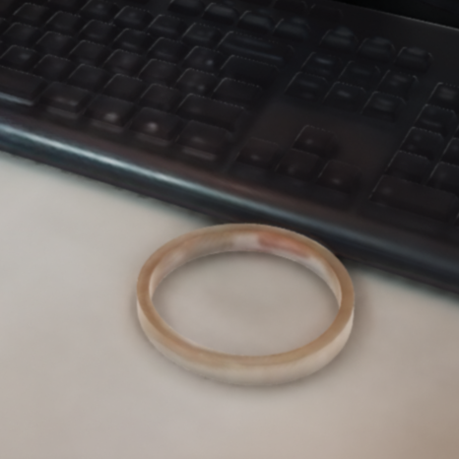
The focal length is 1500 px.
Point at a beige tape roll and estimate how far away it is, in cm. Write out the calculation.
Position in the image: (233, 241)
Opposite edges: (137, 304), (353, 304)
Size in the image = 353 - 137 = 216 px
True size: about 8.7 cm
Distance from the camera = focal length * true size / size in the image = 1500 * 8.7 / 216 = 60.4 cm
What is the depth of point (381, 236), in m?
0.632
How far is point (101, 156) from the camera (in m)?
0.678
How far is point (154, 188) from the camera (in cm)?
66.6
